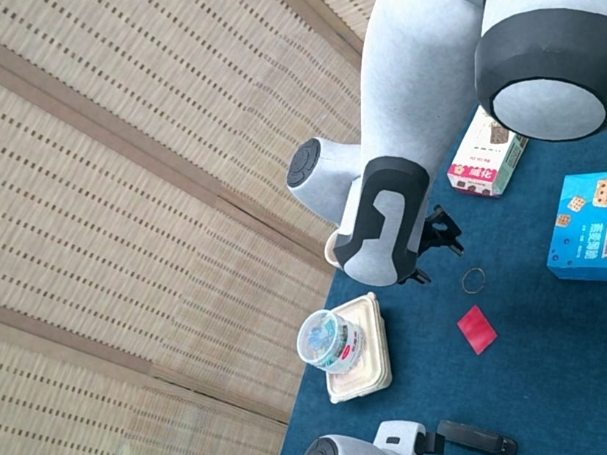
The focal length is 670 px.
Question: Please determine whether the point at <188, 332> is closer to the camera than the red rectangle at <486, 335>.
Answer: nope

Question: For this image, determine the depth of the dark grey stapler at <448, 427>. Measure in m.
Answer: That's 1.05 meters.

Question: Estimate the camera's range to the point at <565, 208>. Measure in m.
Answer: Looks like 1.06 meters.

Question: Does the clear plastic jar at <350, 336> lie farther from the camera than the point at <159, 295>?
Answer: nope

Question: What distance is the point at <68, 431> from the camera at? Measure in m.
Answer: Close to 1.56 meters.

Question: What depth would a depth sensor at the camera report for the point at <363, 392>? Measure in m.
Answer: It's about 1.16 meters away.

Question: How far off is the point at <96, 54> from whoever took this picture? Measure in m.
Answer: Looks like 1.41 meters.

